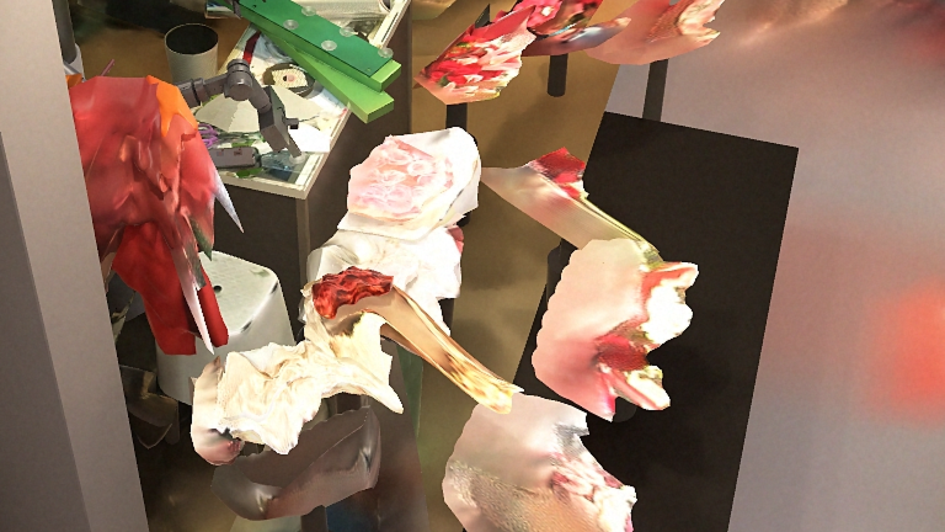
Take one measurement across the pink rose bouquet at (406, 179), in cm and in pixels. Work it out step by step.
Physical size ≈ 36.0 cm
Endpoints: (350, 170), (477, 191)
Size in pixels = sqrt((477 - 350)^2 + (191 - 170)^2) = 129 px
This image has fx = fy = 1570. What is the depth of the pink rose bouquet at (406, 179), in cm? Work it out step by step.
Distance from the camera = focal length * physical size / size in pixels = 1570 * 36.0 / 129 = 438.1 cm
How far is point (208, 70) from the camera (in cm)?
514.9
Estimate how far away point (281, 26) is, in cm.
444.2
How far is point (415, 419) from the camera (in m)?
4.408
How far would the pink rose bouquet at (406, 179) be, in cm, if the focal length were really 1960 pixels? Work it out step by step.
Distance from the camera = focal length * physical size / size in pixels = 1960 * 36.0 / 129 = 547.0 cm
